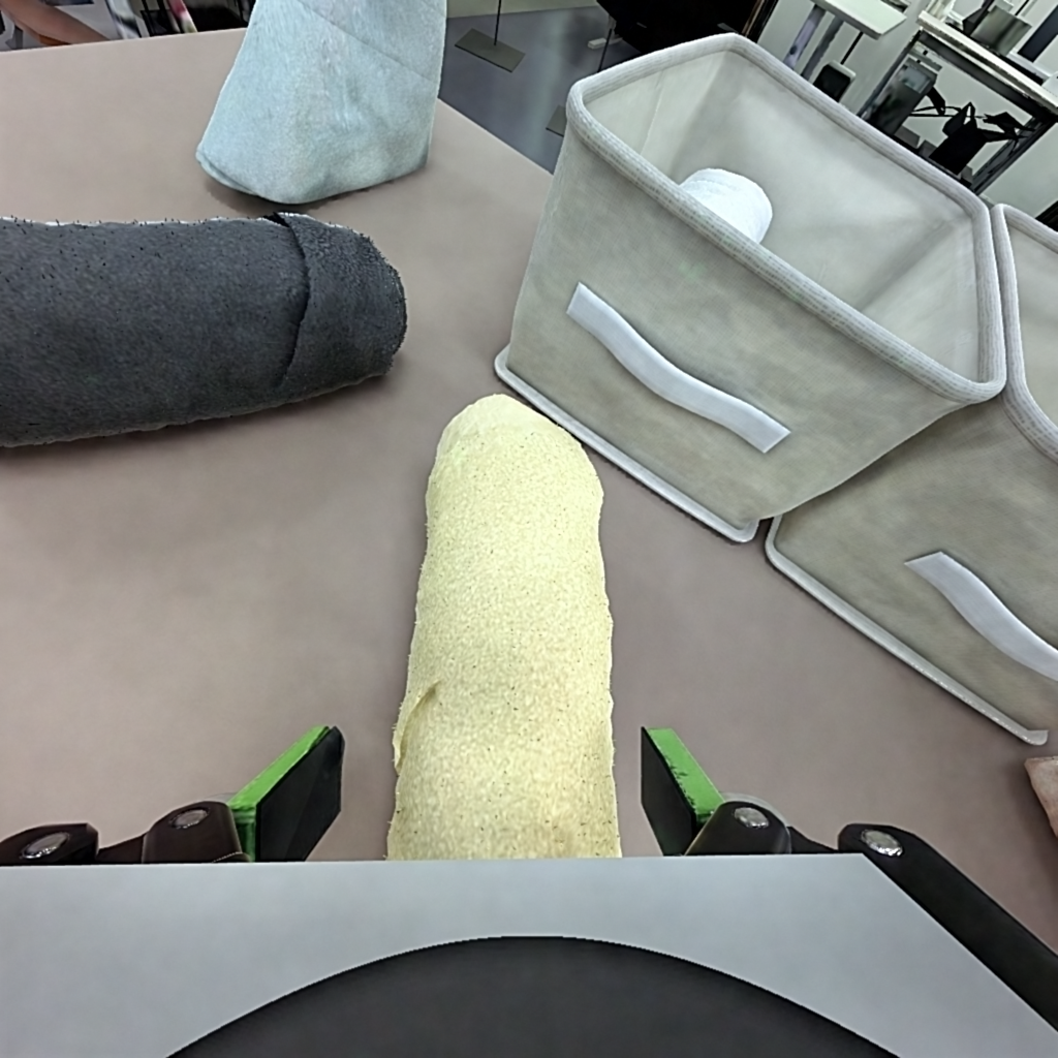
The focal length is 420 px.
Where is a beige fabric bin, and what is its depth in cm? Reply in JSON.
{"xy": [782, 378], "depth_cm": 19.8}
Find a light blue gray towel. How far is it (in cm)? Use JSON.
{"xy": [356, 116], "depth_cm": 30.4}
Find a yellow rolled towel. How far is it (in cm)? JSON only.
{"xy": [515, 702], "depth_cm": 12.7}
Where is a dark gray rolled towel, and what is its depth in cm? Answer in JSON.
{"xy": [66, 339], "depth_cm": 16.1}
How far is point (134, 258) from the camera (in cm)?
16.8
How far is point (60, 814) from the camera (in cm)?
15.1
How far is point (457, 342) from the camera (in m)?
0.302
